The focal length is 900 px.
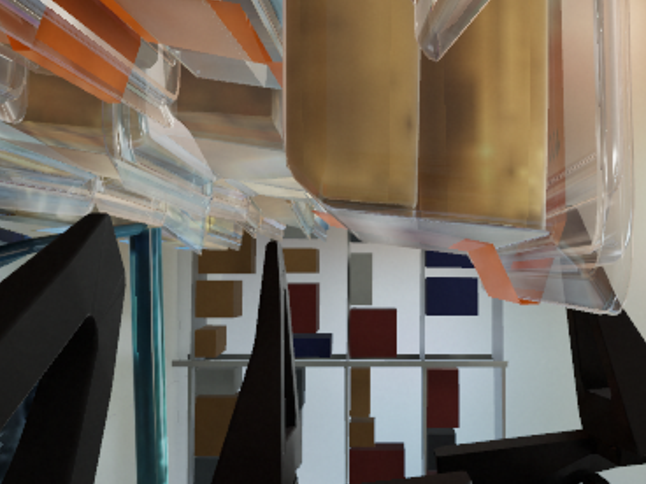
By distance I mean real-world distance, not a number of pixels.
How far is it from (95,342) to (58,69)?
0.413ft

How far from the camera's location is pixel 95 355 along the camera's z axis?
12.3 cm

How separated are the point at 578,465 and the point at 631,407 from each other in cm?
5.4

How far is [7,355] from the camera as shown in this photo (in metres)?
0.096

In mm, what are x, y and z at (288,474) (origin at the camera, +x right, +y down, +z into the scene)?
(-10, 68, 266)

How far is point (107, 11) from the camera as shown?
245 mm

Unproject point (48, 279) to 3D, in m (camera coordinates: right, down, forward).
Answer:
(-0.032, 0.004, 0.107)

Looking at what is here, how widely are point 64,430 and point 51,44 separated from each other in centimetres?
12.7

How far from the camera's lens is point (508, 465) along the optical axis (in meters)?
0.290

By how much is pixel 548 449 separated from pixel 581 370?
1.10 inches

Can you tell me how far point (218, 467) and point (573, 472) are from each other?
4.74 inches

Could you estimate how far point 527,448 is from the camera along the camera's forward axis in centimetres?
29.0

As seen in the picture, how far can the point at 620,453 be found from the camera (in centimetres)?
26.3

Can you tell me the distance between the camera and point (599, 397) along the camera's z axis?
27.3cm

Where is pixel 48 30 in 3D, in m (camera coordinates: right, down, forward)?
(-0.065, -0.050, 0.214)

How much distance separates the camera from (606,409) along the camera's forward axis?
26.7 centimetres

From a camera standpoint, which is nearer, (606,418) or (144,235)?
(606,418)

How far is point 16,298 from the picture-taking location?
0.103m
